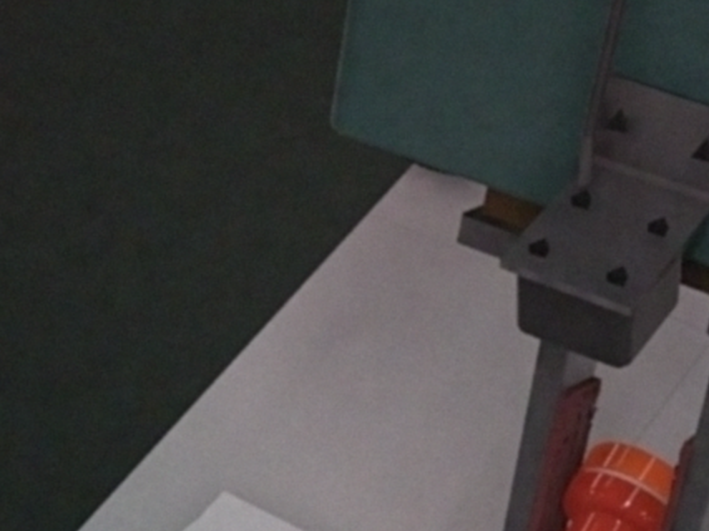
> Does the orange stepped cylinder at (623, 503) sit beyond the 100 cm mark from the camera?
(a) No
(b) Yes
(a) No
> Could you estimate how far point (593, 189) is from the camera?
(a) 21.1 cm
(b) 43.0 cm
(b) 43.0 cm
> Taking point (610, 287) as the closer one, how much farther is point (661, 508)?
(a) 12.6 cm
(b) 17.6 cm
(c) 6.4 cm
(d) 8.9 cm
(c) 6.4 cm
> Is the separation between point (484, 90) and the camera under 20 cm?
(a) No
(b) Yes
(a) No
